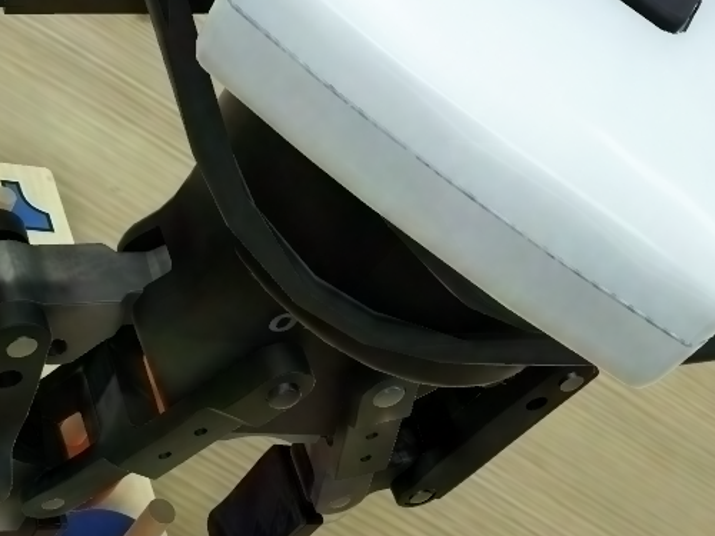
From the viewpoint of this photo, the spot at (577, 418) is 51 centimetres away.
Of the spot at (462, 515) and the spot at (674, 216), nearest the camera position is the spot at (674, 216).
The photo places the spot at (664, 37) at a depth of 15 centimetres.
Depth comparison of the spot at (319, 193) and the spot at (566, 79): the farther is the spot at (319, 193).
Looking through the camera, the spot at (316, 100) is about 14 centimetres away.
